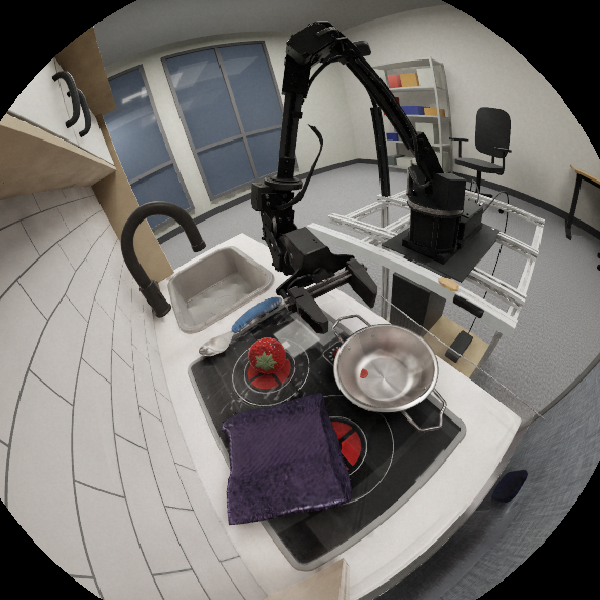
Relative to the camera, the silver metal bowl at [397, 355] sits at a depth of 9.1 inches.
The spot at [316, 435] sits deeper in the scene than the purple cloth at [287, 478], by 1.0 inches.
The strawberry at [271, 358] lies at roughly 9.2 inches from the camera.
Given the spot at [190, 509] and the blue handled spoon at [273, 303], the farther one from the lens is the blue handled spoon at [273, 303].
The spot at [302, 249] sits 9.6 inches from the camera.
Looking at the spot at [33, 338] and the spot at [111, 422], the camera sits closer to the spot at [33, 338].
